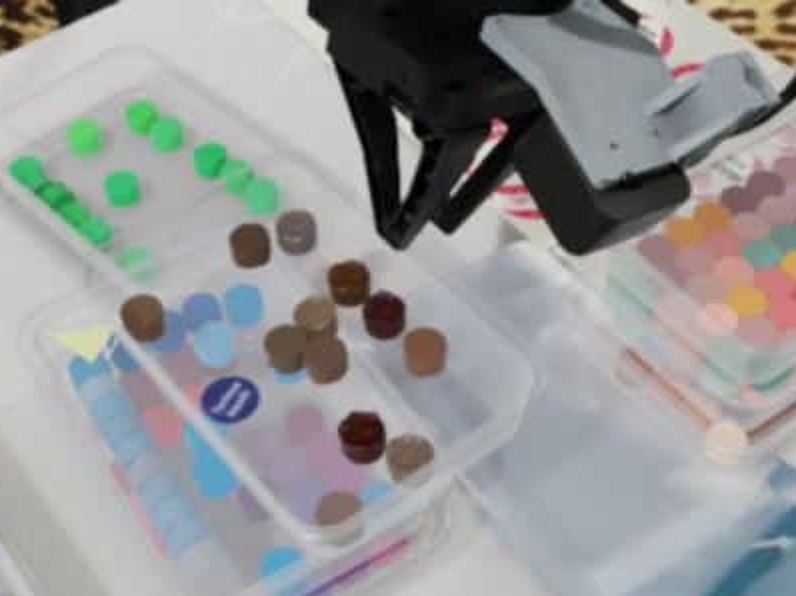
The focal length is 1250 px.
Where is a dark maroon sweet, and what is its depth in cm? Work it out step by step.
Position in the image: (361, 435)
Edge pixels: (362, 412), (362, 463)
Apparent size = 463 − 412 = 51 px
True size ≈ 1.9 cm
Depth = focal length × true size ÷ apparent size = 1250 × 1.9 ÷ 51 = 46.6 cm
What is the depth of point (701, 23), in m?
0.744
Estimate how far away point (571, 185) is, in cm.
37.3
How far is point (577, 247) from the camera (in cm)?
38.1
